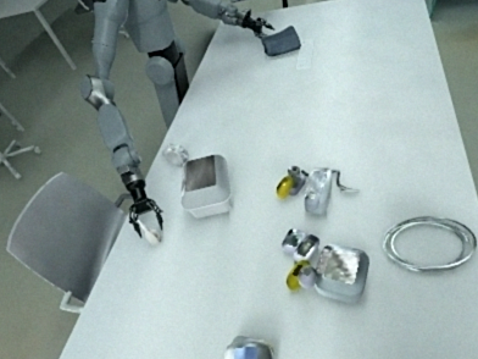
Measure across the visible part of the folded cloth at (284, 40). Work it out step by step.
True size: about 18.2 cm
Opposite edges: (264, 47), (298, 36)
Size in pixels = sqrt((298 - 264)^2 + (47 - 36)^2) = 36 px
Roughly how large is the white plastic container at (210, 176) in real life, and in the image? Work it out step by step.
True size: about 16.3 cm
Opposite edges: (181, 186), (227, 176)
Size in pixels = sqrt((227 - 181)^2 + (186 - 176)^2) = 47 px
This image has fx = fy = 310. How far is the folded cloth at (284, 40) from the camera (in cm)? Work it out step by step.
Distance from the camera = focal length * true size / size in pixels = 310 * 18.2 / 36 = 156.7 cm
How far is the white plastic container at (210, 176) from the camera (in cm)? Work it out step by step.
Distance from the camera = focal length * true size / size in pixels = 310 * 16.3 / 47 = 107.5 cm
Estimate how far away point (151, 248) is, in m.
1.12
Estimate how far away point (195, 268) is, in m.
1.03
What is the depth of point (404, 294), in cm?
83.1
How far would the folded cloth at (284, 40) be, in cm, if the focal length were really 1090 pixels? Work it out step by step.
Distance from the camera = focal length * true size / size in pixels = 1090 * 18.2 / 36 = 551.1 cm
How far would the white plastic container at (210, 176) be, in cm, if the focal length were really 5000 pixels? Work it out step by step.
Distance from the camera = focal length * true size / size in pixels = 5000 * 16.3 / 47 = 1734.0 cm
